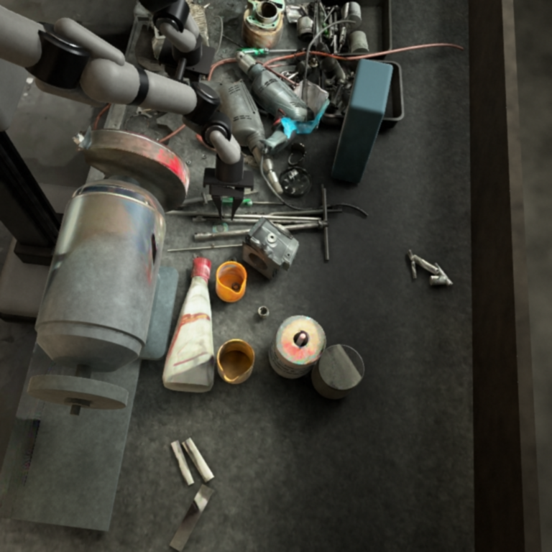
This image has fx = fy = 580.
Q1. Could you check which is nearer to the camera, the bench grinder at [89, 340] or the yellow-brown container at [229, 369]?
A1. The bench grinder

Q2. Could you check which is nearer to the camera, the surface at [70, 4] or the surface at [491, 460]?
A2. The surface at [491, 460]

Q3. depth from camera for the dark cylinder at [342, 361]
A3. ~1.093 m

